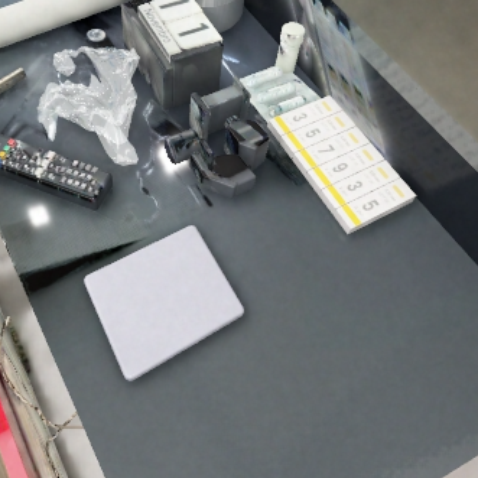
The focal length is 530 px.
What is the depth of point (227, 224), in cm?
59.4
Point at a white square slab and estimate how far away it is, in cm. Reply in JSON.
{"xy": [197, 298], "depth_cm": 53.7}
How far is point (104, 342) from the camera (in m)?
0.523
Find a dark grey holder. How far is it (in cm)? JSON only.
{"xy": [240, 155], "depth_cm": 61.3}
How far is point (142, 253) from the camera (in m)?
0.561
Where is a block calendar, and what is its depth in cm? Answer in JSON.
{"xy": [155, 25], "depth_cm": 64.9}
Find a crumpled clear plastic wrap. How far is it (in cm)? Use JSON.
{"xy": [113, 103], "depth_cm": 66.3}
